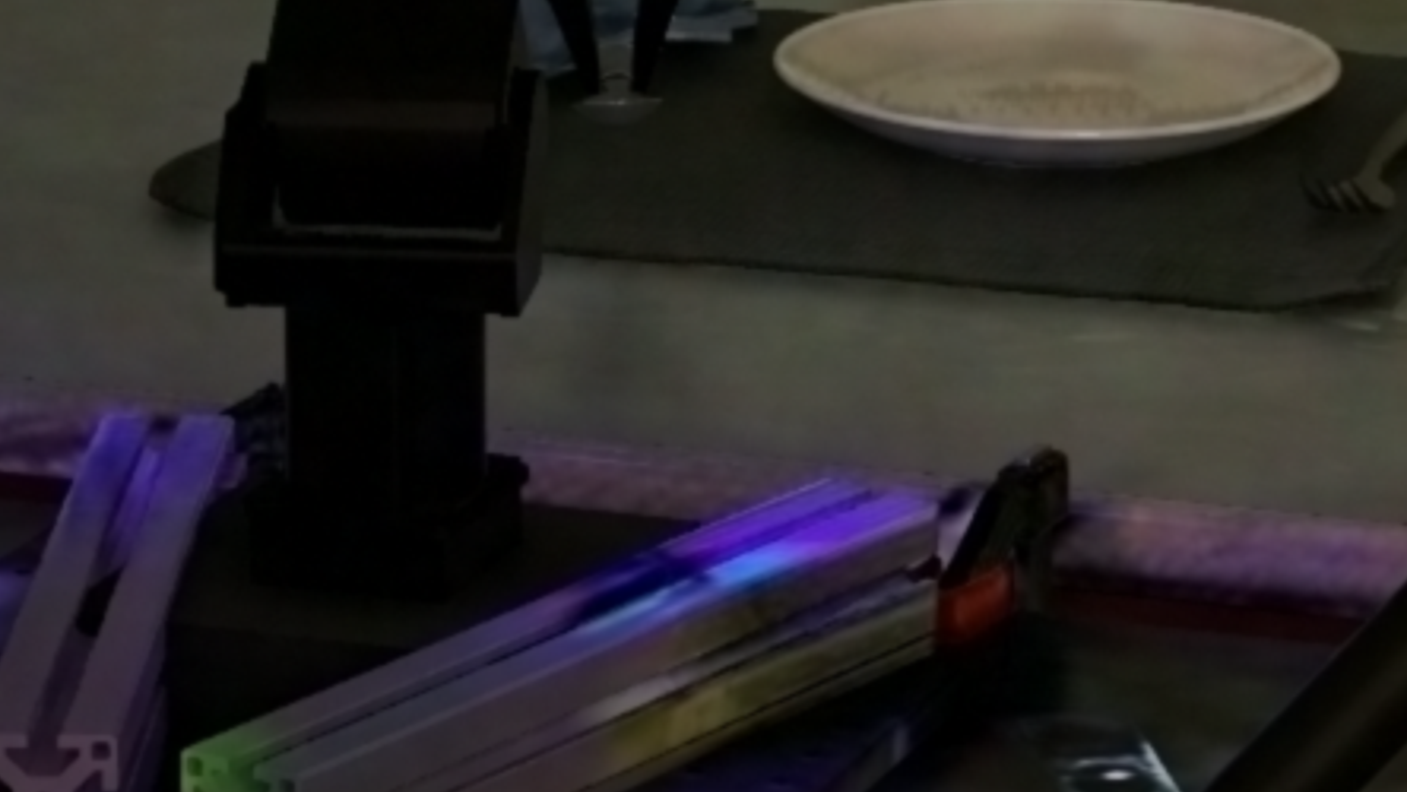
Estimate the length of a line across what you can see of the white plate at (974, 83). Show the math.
True size ≈ 19.1 cm
Edges: (783, 80), (1336, 80)
Apparent size = 1336 − 783 = 553 px
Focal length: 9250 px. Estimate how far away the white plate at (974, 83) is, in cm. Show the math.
Depth = focal length × true size / apparent size = 9250 × 19.1 / 553 = 319.5 cm
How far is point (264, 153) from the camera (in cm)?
261.2
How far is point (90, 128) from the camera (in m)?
3.21
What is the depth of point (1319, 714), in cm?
223.9
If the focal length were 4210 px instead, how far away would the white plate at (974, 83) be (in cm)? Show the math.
Depth = focal length × true size / apparent size = 4210 × 19.1 / 553 = 145.4 cm
